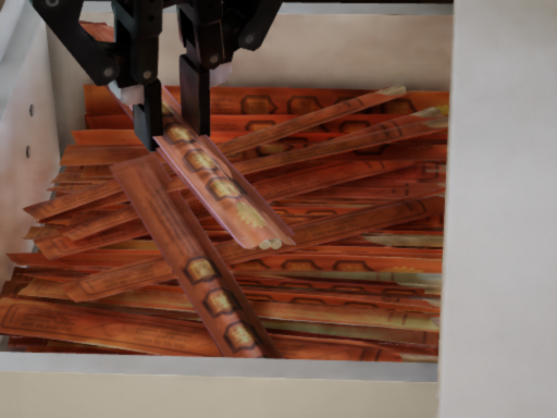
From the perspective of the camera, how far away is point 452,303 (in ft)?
2.699

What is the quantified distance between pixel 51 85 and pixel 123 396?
347 millimetres

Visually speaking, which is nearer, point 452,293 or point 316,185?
point 452,293

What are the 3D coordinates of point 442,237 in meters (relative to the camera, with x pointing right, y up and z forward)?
(0.084, -0.015, 1.100)

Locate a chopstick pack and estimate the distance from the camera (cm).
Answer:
[249,196], 95.6 cm

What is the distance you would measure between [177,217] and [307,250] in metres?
0.068

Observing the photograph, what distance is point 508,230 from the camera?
86.5 centimetres

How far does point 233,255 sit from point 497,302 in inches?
10.89

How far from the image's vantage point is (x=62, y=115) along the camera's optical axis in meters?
1.224

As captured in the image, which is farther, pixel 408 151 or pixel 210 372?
pixel 408 151

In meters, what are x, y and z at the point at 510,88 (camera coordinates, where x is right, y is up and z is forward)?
(0.104, 0.054, 0.963)

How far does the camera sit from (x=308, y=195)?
45.13 inches

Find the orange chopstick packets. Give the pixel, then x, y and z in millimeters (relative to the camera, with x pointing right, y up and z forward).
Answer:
(222,188), at (-25, 9, 952)

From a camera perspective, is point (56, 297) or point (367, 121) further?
point (367, 121)

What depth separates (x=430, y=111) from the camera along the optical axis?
117.1 cm

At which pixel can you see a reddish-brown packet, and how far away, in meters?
[160, 220], 1.093 meters

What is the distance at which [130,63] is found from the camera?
0.968m

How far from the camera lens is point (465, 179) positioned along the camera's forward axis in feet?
2.948

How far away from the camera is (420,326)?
1.040 m

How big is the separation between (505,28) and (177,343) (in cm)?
21.7
